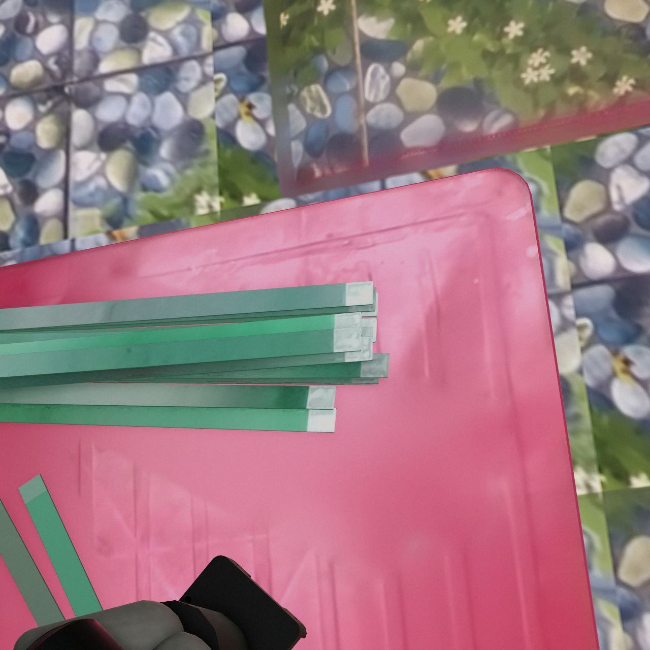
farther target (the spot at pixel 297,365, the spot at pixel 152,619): the spot at pixel 297,365
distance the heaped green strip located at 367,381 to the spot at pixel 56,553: 240 mm
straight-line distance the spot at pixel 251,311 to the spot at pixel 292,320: 32 mm
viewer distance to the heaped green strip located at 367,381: 802 mm
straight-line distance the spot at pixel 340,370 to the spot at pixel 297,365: 29 mm
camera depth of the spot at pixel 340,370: 807 mm
